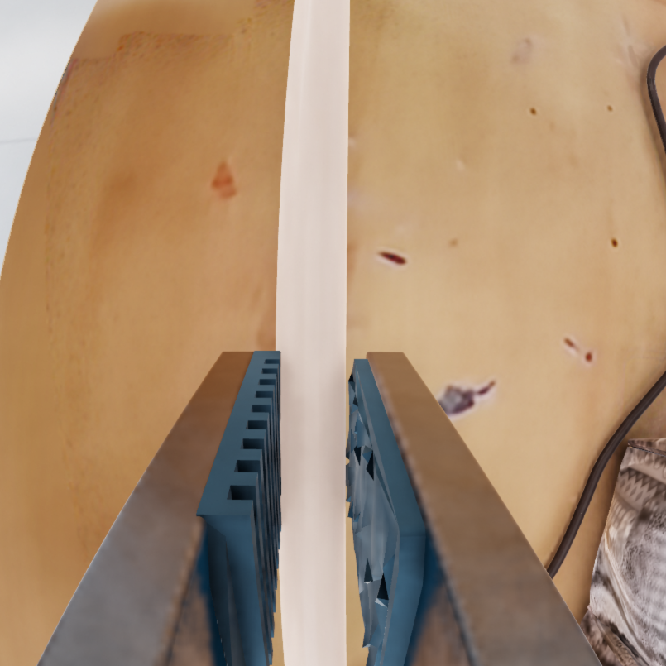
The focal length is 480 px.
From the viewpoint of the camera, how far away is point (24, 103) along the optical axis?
2.939 ft

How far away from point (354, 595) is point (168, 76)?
0.573 ft

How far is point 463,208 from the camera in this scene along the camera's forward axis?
0.455 ft

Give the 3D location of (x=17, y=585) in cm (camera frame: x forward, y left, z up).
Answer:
(12.0, 10.7, -8.0)

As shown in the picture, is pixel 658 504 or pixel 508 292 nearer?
pixel 658 504

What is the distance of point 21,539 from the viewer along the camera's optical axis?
0.121 metres

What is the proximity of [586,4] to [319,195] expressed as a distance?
18.2 centimetres

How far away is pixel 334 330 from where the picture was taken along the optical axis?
70 mm

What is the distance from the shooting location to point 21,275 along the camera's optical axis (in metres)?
0.129

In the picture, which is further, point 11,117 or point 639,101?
point 11,117

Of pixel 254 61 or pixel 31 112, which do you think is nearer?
pixel 254 61

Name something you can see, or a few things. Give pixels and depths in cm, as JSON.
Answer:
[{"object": "pale thin stick", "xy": [316, 53], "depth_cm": 7.4}]

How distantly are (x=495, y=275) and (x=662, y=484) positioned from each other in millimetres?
77

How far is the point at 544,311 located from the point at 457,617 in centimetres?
13.0

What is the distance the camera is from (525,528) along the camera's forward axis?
5.16 inches

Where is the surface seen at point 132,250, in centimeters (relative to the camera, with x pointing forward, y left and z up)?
(13.2, 5.9, 2.6)

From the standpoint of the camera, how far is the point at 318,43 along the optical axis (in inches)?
2.91

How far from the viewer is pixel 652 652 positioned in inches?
3.27
